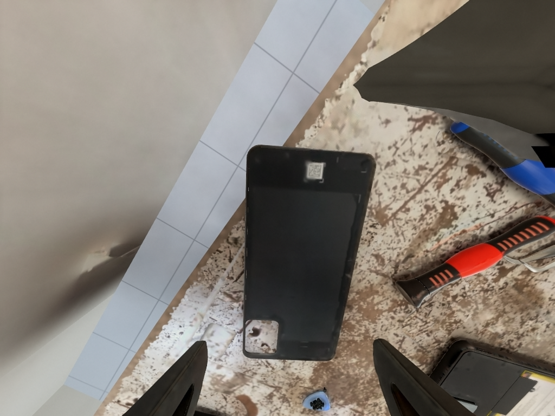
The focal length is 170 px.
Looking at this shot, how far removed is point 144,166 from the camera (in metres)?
0.554

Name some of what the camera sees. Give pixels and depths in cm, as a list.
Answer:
- blue pick (321, 392): 13.8 cm
- steel curved tweezers (542, 254): 10.7 cm
- black phone back cover (296, 194): 9.6 cm

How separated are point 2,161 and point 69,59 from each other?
195 mm

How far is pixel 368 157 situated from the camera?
9.1cm

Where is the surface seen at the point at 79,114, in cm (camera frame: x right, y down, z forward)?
(-37.8, -17.9, 31.8)

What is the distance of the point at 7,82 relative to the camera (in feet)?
0.747

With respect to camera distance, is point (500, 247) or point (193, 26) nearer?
point (500, 247)

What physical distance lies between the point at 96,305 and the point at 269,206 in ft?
4.244

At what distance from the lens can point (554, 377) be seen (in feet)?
0.401

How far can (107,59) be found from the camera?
0.305 meters

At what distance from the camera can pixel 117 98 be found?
35.8cm

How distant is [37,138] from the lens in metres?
0.287

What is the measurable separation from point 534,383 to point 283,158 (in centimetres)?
24.7

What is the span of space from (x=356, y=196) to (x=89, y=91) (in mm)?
497

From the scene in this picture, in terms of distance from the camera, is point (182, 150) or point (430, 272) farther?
point (182, 150)

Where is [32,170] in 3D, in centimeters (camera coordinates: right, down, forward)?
(-45.2, -6.9, 30.7)

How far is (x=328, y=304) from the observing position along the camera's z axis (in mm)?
116

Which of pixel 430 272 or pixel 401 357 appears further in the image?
pixel 430 272
